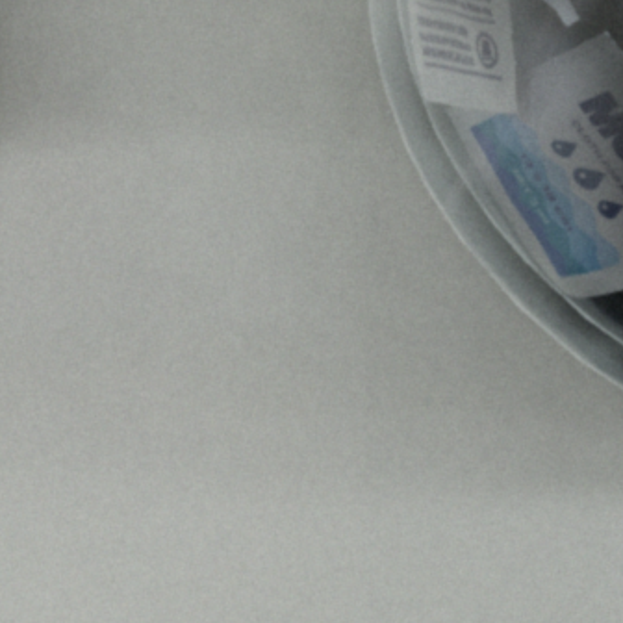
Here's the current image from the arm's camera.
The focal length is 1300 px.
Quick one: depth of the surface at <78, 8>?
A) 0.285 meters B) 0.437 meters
A
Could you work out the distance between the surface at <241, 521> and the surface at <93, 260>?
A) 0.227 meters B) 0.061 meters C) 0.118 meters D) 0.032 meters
B
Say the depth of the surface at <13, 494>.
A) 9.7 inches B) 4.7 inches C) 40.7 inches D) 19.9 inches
A
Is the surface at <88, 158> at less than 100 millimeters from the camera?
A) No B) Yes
A
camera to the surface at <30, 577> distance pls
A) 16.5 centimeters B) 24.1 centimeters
B
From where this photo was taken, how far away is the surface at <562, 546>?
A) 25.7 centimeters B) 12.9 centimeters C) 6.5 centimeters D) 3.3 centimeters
A
